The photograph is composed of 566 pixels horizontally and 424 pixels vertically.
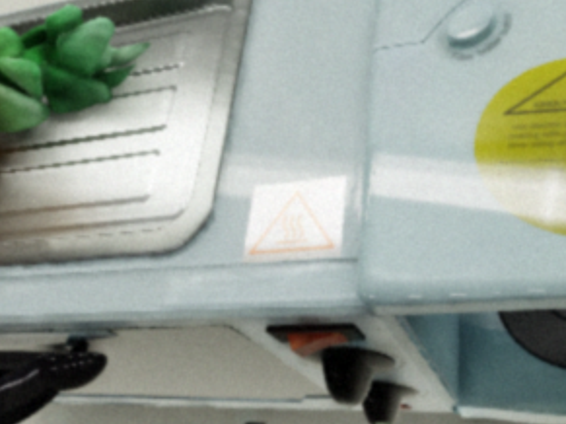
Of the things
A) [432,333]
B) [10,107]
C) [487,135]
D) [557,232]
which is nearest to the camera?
[557,232]

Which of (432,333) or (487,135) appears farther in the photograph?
(432,333)

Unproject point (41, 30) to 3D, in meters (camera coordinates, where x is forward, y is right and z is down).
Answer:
(0.270, -0.105, -0.081)

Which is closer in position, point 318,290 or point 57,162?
point 318,290

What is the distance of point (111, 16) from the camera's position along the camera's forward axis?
310mm

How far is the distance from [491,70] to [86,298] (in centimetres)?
16.5

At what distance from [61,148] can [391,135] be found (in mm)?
161

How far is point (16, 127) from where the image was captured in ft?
0.907

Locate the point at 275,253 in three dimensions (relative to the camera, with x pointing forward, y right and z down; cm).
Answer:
(20.0, -0.2, 1.4)

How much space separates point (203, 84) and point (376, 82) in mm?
89

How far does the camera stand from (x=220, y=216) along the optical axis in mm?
217

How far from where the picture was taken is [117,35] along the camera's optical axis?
0.309m

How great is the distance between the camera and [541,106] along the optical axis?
0.182 m

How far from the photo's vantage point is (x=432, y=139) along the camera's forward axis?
7.55 inches

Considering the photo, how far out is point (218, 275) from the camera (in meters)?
0.205

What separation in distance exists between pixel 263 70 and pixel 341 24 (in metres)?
0.038

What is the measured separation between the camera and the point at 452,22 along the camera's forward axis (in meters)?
0.206
